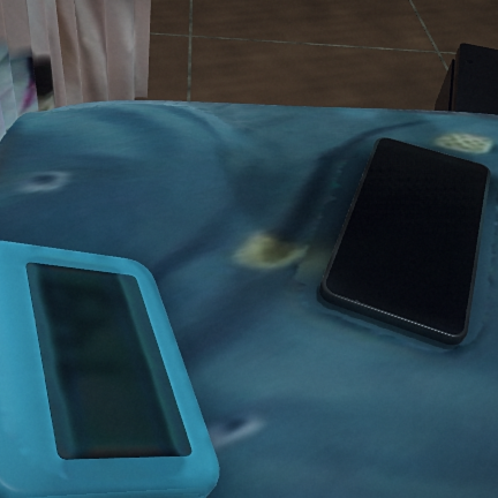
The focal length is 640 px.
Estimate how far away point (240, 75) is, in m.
1.416
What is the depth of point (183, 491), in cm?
24.4
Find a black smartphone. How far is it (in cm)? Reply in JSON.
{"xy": [415, 204], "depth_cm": 40.5}
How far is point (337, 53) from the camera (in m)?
1.514
